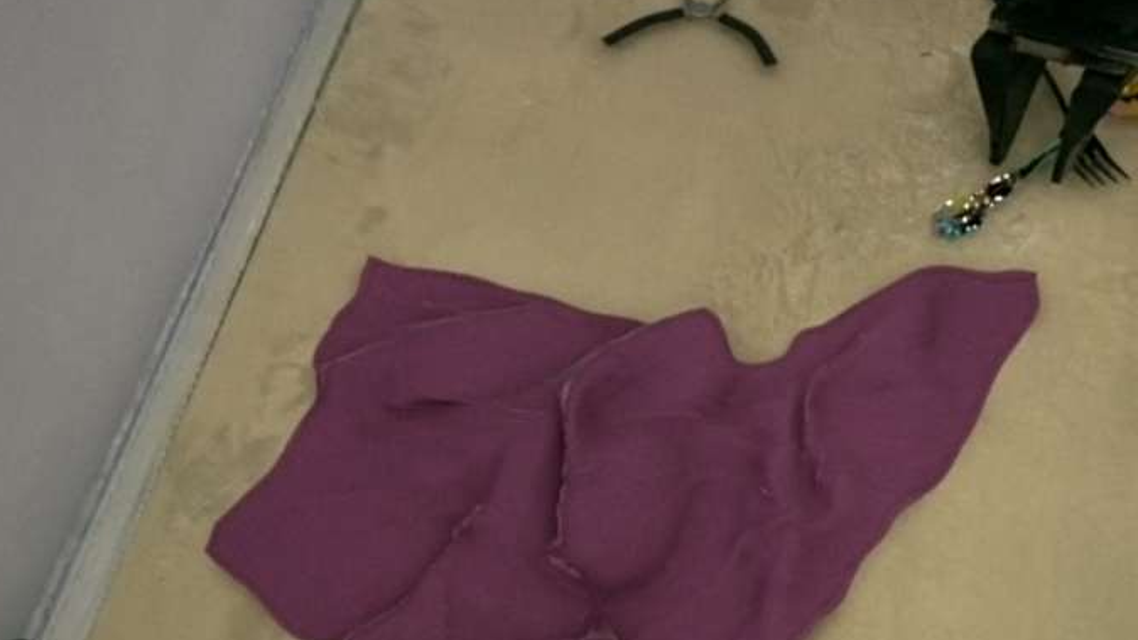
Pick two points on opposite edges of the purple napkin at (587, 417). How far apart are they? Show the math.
Actual size ~ 33.6 cm
Endpoints: (366, 262), (844, 598)
Apparent size = sqrt((844 - 366)**2 + (598 - 262)**2) = 584 px
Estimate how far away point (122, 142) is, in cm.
66.2
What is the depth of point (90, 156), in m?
0.633
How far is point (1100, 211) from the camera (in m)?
0.703
